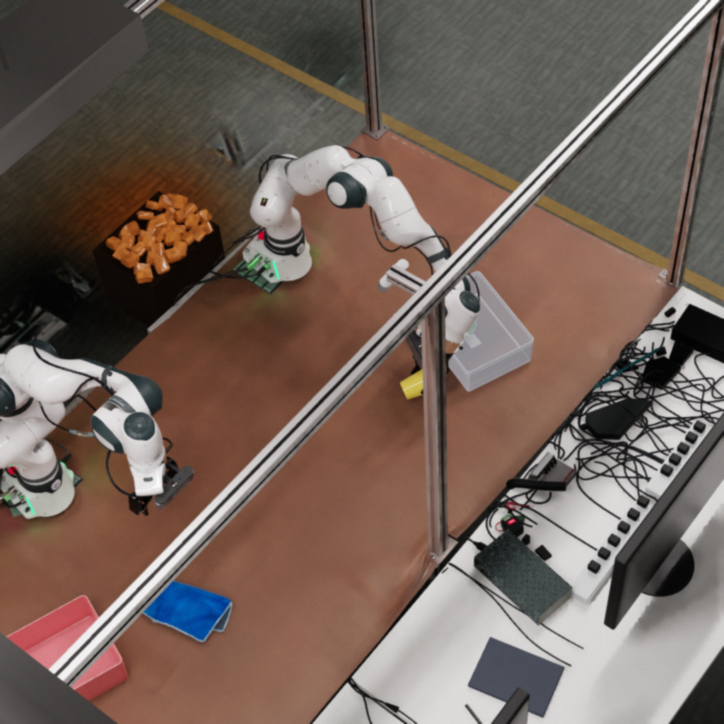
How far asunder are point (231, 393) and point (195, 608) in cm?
71.5

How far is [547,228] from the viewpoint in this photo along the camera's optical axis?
4.78 m

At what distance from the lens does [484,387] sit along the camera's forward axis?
4.42m

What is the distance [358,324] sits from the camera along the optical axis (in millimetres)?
4587

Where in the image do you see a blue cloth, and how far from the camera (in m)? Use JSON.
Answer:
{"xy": [195, 621], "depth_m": 4.005}

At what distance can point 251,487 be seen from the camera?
9.473 feet

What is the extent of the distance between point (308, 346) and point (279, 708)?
1170mm

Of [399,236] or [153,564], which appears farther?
[399,236]

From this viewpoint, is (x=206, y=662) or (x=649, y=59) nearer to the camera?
(x=649, y=59)

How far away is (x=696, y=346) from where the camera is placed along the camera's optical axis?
4448 millimetres

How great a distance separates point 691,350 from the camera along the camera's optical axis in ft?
14.55

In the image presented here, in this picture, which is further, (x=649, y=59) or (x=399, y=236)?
(x=399, y=236)

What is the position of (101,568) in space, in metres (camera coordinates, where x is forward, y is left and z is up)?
(4.130, 0.720, -0.570)

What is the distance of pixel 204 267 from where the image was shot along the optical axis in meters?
5.52

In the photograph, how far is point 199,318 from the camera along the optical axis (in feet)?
15.20

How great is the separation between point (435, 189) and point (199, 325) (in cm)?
91.7

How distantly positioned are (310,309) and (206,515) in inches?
72.48

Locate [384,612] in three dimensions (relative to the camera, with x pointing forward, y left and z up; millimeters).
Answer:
(4003, -62, -672)
